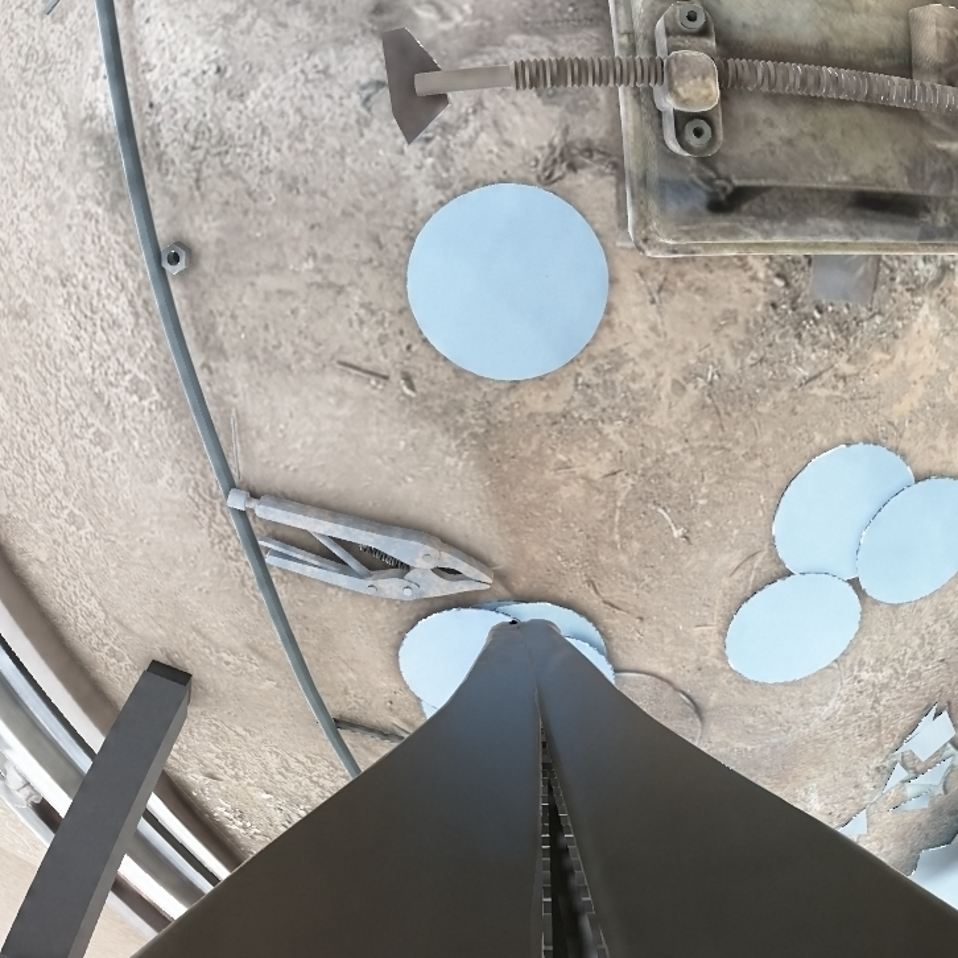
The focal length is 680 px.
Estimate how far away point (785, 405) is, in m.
0.41
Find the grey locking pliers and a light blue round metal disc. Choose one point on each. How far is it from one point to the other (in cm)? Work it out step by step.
Grey locking pliers: at (424, 550), depth: about 45.7 cm
Light blue round metal disc: at (527, 287), depth: about 37.8 cm
Gap in the image plane: about 17.0 cm
Depth gap = 45.7 - 37.8 = 7.9 cm
Straight-line distance = sqrt(gap in the image plane^2 + depth gap^2) = sqrt(17.0^2 + 7.9^2) = 18.7 cm
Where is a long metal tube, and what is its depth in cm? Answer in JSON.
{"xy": [32, 631], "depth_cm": 50.7}
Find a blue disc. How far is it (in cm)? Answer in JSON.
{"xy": [837, 499], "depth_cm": 44.2}
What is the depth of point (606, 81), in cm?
23.3
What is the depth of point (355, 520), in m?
0.46
